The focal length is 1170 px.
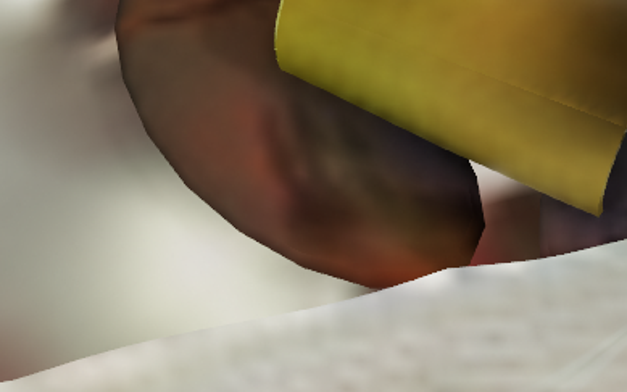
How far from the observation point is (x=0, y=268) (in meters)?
0.223

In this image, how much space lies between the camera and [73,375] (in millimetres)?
133

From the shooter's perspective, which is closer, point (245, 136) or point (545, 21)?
point (545, 21)

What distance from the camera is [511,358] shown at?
14.8 cm

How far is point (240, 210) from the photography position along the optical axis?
0.698 ft

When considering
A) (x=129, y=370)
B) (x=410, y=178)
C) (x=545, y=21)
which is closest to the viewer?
(x=129, y=370)

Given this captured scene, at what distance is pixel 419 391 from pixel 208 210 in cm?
9.0

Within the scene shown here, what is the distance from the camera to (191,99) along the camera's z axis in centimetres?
22.5

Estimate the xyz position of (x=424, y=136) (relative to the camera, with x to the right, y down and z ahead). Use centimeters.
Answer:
(2.0, -1.1, 21.4)

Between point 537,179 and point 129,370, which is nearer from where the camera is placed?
point 129,370

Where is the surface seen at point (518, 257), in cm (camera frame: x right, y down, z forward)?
(3.8, 1.1, 21.4)

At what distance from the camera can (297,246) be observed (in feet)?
0.682

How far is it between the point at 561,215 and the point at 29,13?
0.416ft

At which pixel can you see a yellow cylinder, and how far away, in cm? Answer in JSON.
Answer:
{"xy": [508, 66], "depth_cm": 19.3}

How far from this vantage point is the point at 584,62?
7.35 inches

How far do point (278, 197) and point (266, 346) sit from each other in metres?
0.070

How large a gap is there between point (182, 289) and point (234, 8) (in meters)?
0.058

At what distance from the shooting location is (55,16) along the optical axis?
0.846 feet
